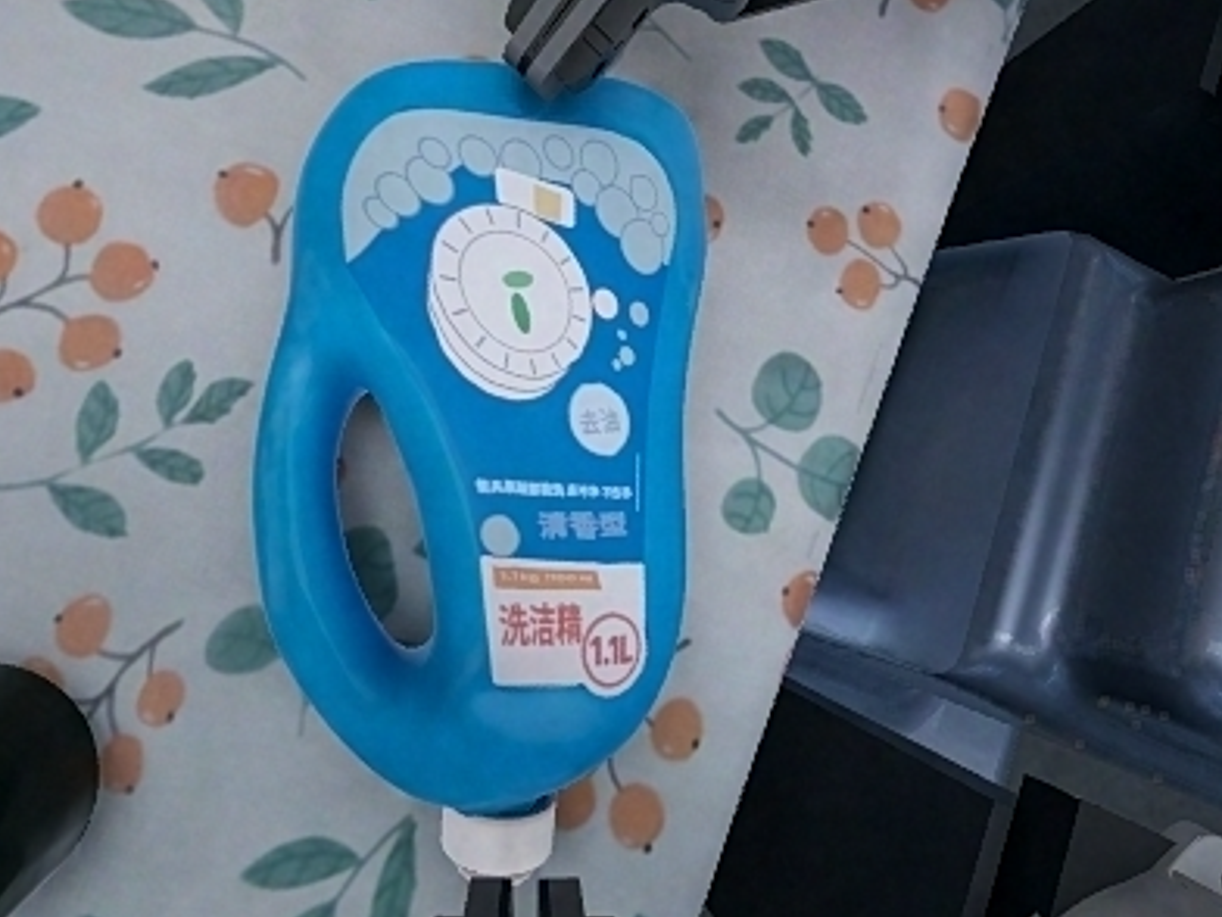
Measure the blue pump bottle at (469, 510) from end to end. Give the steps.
Physical span: about 21.0 cm
Edges: (451, 807), (498, 62)
Apparent span = sqrt((498 - 451)^2 + (807 - 62)^2) = 746 px
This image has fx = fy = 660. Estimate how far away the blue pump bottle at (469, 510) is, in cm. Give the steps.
Depth = focal length * physical span / apparent span = 660 * 21.0 / 746 = 18.6 cm
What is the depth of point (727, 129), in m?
0.283
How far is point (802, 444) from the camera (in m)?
0.269
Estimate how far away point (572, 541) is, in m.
0.184
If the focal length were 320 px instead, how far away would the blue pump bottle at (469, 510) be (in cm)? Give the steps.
Depth = focal length * physical span / apparent span = 320 * 21.0 / 746 = 9.0 cm
